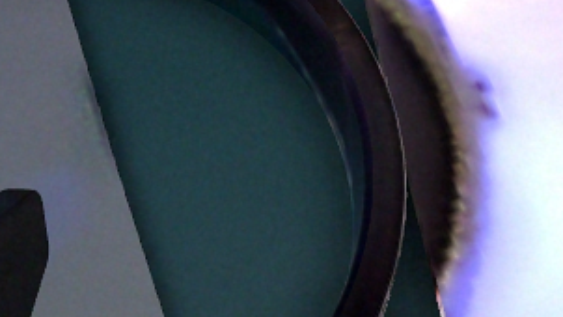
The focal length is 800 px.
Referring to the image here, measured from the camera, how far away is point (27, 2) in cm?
23.4

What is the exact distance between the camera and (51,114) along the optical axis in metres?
0.22

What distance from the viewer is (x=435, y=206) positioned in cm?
19.4

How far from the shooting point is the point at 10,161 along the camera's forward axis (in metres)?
0.21

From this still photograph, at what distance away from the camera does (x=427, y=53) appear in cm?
21.7

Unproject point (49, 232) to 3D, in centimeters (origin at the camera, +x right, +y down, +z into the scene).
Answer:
(-5.7, 1.8, 20.0)

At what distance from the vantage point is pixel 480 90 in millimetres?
211

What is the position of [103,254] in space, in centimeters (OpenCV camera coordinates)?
(-4.3, 2.3, 19.7)

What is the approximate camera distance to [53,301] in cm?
19.1

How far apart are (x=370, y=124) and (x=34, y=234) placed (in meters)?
0.10

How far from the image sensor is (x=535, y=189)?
7.72 inches

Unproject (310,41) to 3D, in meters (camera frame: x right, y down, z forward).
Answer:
(0.008, -0.029, 0.207)

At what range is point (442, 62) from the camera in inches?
8.48

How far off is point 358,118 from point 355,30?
0.02 metres
